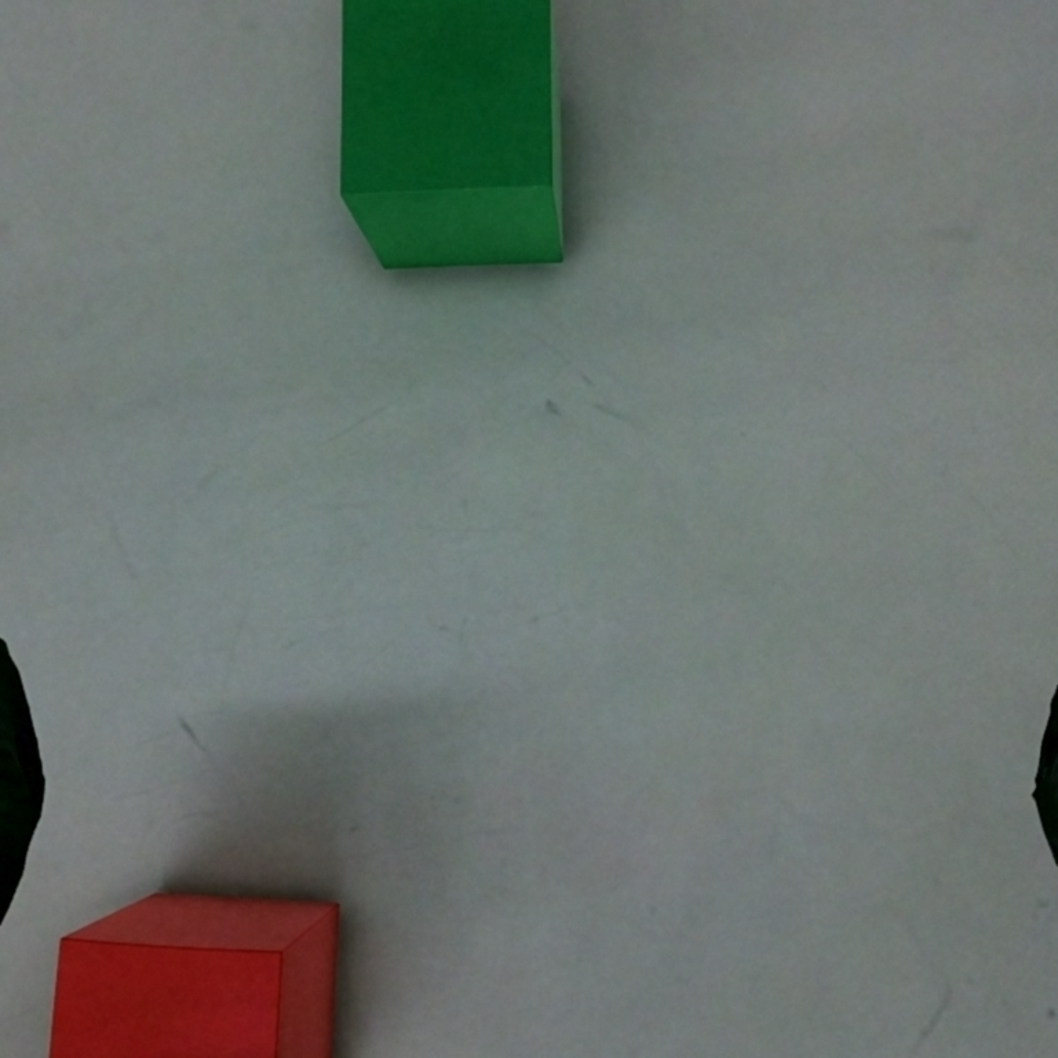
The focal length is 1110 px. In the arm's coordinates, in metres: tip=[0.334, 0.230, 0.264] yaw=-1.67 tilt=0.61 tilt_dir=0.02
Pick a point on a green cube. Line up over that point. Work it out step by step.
Green cube: at (447, 113)
Spot straight below the gripper: (591, 676)
Gap right in the image ≈ -0.032 m
Gap up in the image ≈ 0.130 m
Image right, in the arm's axes = (cos(yaw), sin(yaw)) = (cos(-1.67), sin(-1.67)) = (-0.099, -0.995)
Image up, in the arm's axes = (-sin(yaw), cos(yaw)) = (0.995, -0.099)
Move = gap right × image right + gap up × image up = -0.032 × (-0.099, -0.995) + 0.130 × (0.995, -0.099) = (0.133, 0.019) m
New position = tip + move = (0.334, 0.230) + (0.133, 0.019) = (0.467, 0.249) m
Length of the move = √(0.133² + 0.019²) = 0.134 m
Lined up to begin with (within 0.02 m)? 0.134 ≥ 0.02, so no
